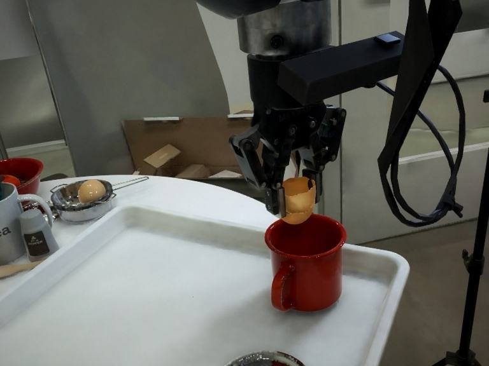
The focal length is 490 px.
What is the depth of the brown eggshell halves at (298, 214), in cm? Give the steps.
Actual size: about 3.4 cm
Edge pixels: (284, 220), (313, 209)
Apparent size = sqrt((313 - 284)^2 + (220 - 209)^2) = 31 px
Distance = focal length * actual size / apparent size = 490 * 3.4 / 31 = 53.7 cm
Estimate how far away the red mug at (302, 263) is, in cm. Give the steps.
Actual size: about 7.9 cm
Edge pixels: (271, 267), (342, 259)
Apparent size = sqrt((342 - 271)^2 + (267 - 259)^2) = 71 px
Distance = focal length * actual size / apparent size = 490 * 7.9 / 71 = 54.5 cm
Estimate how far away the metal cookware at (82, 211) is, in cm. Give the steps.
Actual size: about 8.1 cm
Edge pixels: (58, 213), (110, 210)
Apparent size = sqrt((110 - 58)^2 + (213 - 210)^2) = 52 px
Distance = focal length * actual size / apparent size = 490 * 8.1 / 52 = 76.3 cm
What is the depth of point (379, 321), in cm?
50.3
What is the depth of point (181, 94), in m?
1.375
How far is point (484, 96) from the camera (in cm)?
82.9
